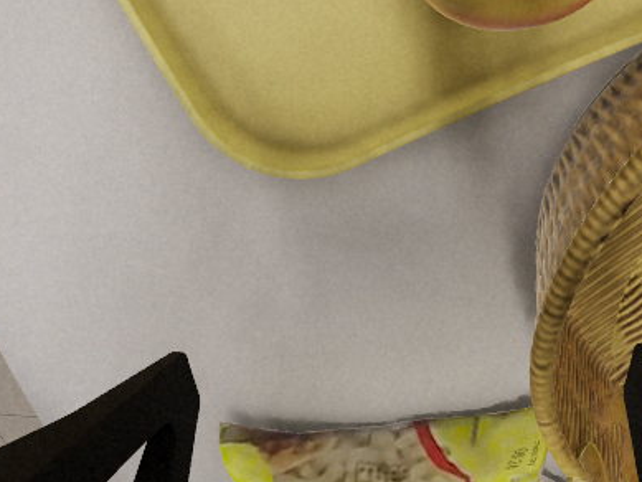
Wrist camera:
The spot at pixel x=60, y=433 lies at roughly 3.1 inches from the camera.
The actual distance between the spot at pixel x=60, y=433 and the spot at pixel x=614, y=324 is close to 9.5 inches.
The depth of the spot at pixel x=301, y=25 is 8.0 inches.
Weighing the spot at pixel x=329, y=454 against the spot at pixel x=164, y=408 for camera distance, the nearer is the spot at pixel x=164, y=408.
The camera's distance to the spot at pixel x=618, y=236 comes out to 8.8 inches.
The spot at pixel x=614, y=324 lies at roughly 9.8 inches from the camera.
